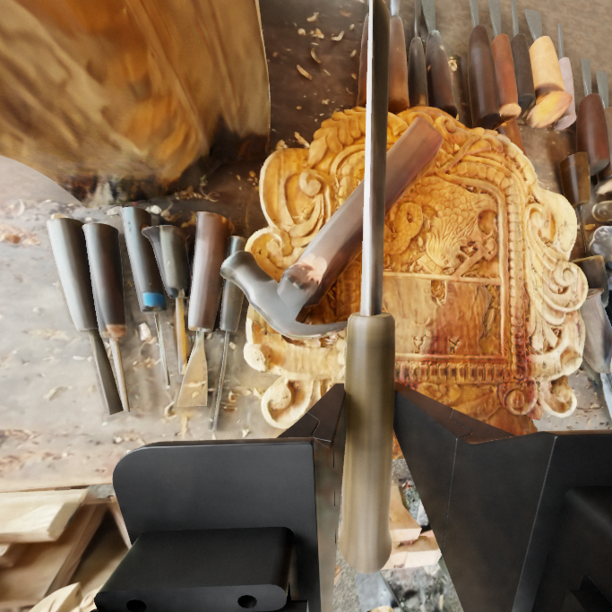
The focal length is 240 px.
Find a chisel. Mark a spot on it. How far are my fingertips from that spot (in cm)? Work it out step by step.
Where the fingertips would meet: at (362, 395), depth ~ 10.8 cm
Chisel: at (81, 302), depth ~ 24.5 cm
Ahead = object depth - fingertip depth = 24.5 - 10.8 = 13.7 cm
Right of the fingertips ~ -27.7 cm
Down from the fingertips ~ -6.0 cm
Total distance = sqrt(ahead**2 + right**2 + down**2) = sqrt(13.7**2 + (-27.7)**2 + (-6.0)**2) = 31.5 cm
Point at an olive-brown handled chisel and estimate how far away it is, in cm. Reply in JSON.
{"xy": [368, 432], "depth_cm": 9.0}
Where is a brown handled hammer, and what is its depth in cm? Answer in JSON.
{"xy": [316, 262], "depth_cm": 20.8}
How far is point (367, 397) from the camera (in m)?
0.087
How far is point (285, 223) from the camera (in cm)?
24.0
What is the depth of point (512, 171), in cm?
27.6
